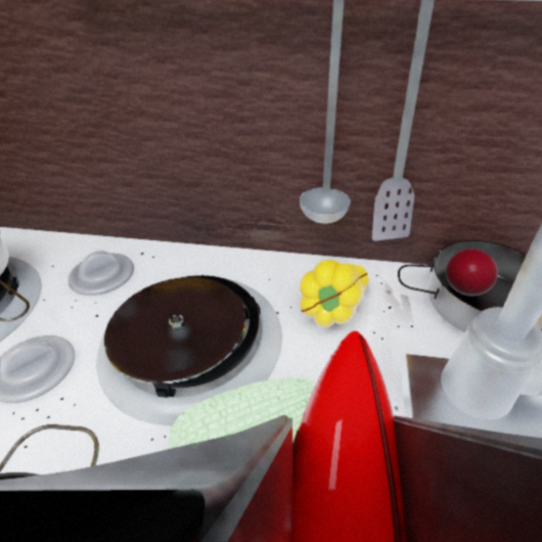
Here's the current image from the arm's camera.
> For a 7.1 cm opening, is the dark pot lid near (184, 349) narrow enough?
nope
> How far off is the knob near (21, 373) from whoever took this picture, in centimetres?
25.3 cm
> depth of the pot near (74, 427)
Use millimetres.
154 mm
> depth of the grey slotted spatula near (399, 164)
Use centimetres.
28.2 cm
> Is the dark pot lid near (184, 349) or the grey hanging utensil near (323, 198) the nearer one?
the dark pot lid
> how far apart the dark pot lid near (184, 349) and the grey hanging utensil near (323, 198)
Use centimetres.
15.8 cm
